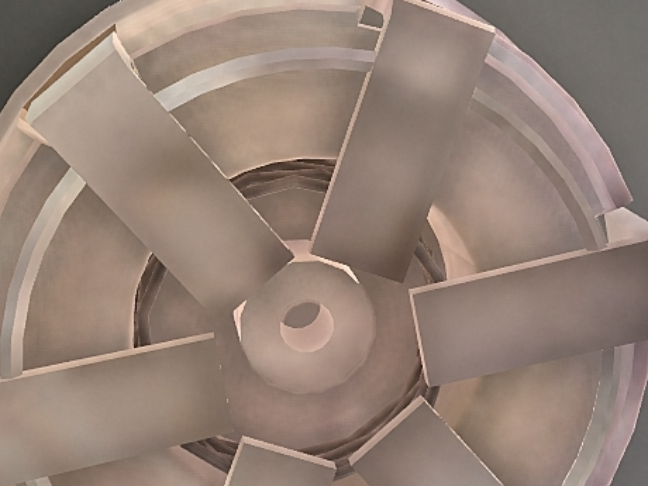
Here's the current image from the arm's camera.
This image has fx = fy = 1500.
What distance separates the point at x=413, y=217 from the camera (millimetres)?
The depth of the point at x=413, y=217 is 121 mm.
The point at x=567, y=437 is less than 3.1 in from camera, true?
No
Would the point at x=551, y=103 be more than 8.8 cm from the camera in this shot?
Yes
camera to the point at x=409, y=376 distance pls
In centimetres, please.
Along the camera's viewing axis, the point at x=409, y=376 is 14.2 cm out.
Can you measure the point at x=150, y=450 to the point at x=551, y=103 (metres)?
The point at x=551, y=103 lies at a distance from the point at x=150, y=450 of about 0.044 m.
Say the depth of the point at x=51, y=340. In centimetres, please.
The point at x=51, y=340 lies at roughly 12.7 cm from the camera.
